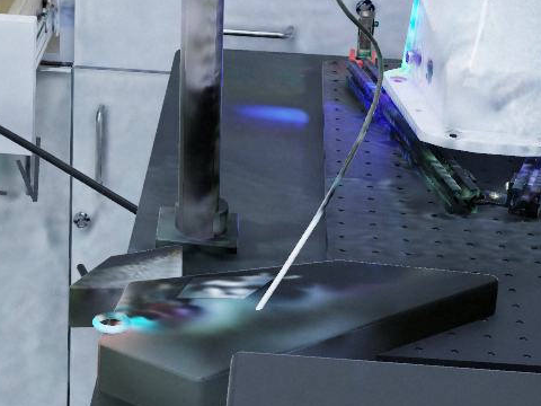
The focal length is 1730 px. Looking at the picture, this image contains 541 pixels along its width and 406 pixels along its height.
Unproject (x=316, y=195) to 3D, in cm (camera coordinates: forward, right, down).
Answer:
(149.5, 3.9, -0.6)

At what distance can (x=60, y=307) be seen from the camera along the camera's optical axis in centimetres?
220.8

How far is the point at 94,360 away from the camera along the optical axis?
2241 millimetres

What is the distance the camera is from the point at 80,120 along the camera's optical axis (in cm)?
210.0

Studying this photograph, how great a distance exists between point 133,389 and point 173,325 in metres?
0.057

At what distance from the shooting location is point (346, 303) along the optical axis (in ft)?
4.038

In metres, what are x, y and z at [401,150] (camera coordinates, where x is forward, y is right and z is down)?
(1.557, 0.117, -0.047)

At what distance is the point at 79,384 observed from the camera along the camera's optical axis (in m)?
2.257

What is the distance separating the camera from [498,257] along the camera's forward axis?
1378 mm

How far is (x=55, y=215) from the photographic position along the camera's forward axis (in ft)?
7.064

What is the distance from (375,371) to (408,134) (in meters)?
0.519

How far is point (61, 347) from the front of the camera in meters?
2.234

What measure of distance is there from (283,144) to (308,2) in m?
0.473

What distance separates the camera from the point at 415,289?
4.127ft

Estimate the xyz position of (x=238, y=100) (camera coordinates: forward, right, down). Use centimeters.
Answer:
(168.8, -3.1, -9.9)

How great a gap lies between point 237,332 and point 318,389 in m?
0.167
